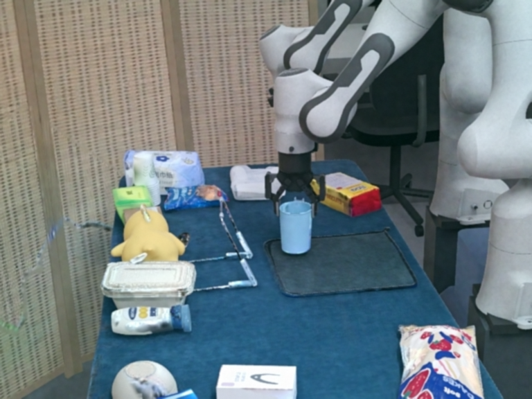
Measured side to side, is the light blue cup seen at [289, 211] larger than 10 centimeters?
Options: Yes | No
No
How far from the camera would you say the squeeze bottle seen at [126, 321] is?
Options: 47 centimeters | 25 centimeters | 88 centimeters | 163 centimeters
163 centimeters
What distance separates the dark gray mat from the camera?
Options: 418 centimeters | 896 centimeters | 195 centimeters
195 centimeters
